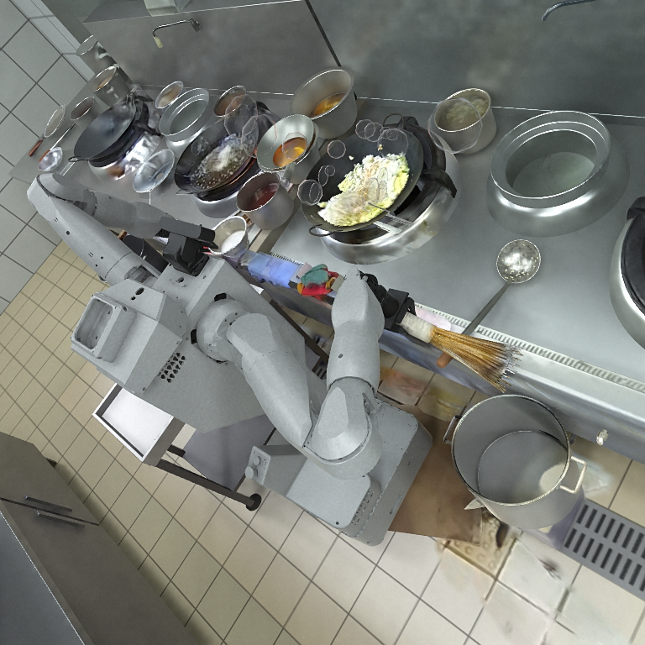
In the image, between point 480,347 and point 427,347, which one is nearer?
point 480,347

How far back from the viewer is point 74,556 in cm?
208.8

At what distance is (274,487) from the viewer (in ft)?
5.870

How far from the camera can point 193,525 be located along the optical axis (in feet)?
8.357

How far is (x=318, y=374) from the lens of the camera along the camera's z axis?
2652 millimetres

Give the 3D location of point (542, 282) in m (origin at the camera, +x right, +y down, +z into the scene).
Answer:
(0.627, -0.113, 1.529)

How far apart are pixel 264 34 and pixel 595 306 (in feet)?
5.719

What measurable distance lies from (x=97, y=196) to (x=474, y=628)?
1875 mm

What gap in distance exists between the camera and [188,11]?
2.447 m

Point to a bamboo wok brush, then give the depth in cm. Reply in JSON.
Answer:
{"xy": [470, 353], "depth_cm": 133.7}

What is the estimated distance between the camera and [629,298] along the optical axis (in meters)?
1.309

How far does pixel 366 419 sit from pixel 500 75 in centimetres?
136.8

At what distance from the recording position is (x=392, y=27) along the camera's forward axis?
72.53 inches

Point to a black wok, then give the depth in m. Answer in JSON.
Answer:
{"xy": [413, 151], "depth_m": 1.800}

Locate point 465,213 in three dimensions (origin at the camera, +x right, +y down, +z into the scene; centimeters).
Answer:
(47.2, -35.9, 177.3)

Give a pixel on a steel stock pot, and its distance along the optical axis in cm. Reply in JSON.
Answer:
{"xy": [535, 477], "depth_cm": 164.1}

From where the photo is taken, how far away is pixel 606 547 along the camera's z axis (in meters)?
1.768

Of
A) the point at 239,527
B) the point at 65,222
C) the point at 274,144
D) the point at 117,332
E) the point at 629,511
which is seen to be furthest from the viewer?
the point at 239,527

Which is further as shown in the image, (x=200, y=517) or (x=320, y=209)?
(x=200, y=517)

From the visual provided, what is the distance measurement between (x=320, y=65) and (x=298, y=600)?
7.154ft
